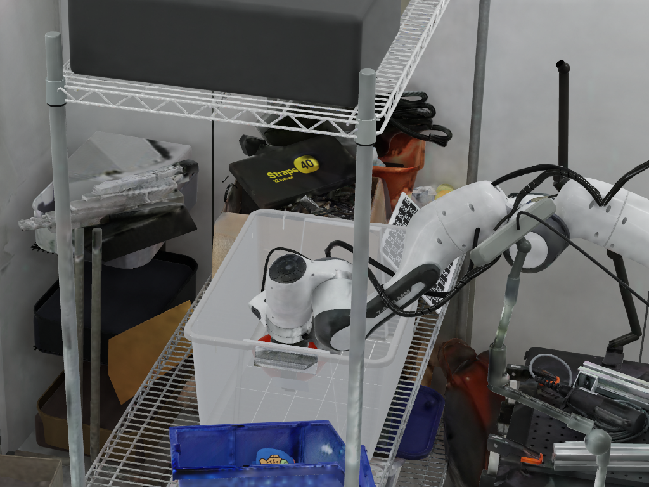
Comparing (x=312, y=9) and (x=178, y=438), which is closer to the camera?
(x=312, y=9)

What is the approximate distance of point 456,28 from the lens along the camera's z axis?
400.0cm

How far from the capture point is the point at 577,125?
4.029 m

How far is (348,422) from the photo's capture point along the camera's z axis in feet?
9.318

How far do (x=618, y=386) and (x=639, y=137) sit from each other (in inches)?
34.41

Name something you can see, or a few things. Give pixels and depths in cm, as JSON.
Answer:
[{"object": "black box", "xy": [314, 175], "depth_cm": 371.2}]

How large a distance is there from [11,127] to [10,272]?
0.375 metres

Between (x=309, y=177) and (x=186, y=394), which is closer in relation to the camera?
(x=309, y=177)

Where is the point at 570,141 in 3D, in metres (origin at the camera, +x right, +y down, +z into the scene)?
(0.585, -0.243, 4.051)

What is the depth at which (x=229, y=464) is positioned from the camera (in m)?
3.099

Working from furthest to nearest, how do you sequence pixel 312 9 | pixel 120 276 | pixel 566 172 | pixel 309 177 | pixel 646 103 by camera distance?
pixel 120 276
pixel 646 103
pixel 309 177
pixel 566 172
pixel 312 9

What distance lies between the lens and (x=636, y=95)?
3956mm

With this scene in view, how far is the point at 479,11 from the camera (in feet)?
12.709

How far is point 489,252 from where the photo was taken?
2.695 m

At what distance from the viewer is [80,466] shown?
3.020 metres

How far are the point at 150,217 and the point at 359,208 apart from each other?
131.4cm

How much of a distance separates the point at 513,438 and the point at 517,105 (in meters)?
1.079

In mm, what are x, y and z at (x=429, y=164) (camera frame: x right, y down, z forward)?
(257, -193, 4177)
